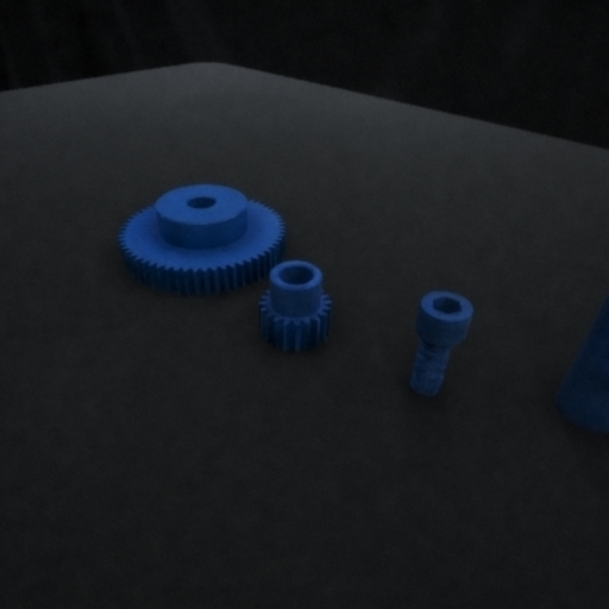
Which sits closer to the camera, the small blue gear at pixel x=293, y=288 or the big blue round gear at pixel x=163, y=257, in this frame? The small blue gear, by the look of it.
What is the Euclidean distance between point x=177, y=512 and the small blue gear at pixel x=293, y=288? About 6.3 cm, straight-line.
Can you measure point x=284, y=401 to the small blue fastener at pixel x=447, y=307? ~4.9 cm
please estimate depth for the small blue fastener at pixel x=447, y=307 I'd estimate 12.2 cm.
At what distance from the camera does point x=284, y=401 appear? Depth: 12.9 cm.
